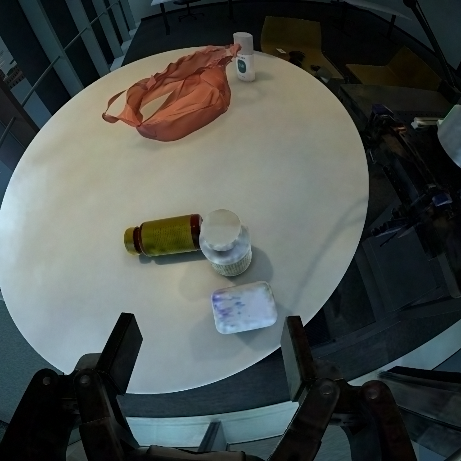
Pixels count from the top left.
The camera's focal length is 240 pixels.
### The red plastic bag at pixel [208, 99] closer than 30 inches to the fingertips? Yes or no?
Yes.

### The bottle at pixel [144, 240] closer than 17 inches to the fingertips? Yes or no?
Yes.

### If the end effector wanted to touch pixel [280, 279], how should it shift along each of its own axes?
3.0 inches to the right, 3.6 inches down and 6.1 inches forward.

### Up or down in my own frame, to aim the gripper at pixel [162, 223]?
Down.

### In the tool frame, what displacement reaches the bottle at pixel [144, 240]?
3.9 inches to the left, 1.6 inches down and 6.6 inches forward.

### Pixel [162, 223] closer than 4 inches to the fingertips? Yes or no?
No.

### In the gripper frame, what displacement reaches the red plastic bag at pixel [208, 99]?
1.1 inches to the left, 5.7 inches up and 13.6 inches forward.

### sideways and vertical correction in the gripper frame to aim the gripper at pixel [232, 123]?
0.5 inches to the right and 4.0 inches up.

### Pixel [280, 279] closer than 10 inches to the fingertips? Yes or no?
Yes.

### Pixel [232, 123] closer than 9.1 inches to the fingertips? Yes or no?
No.

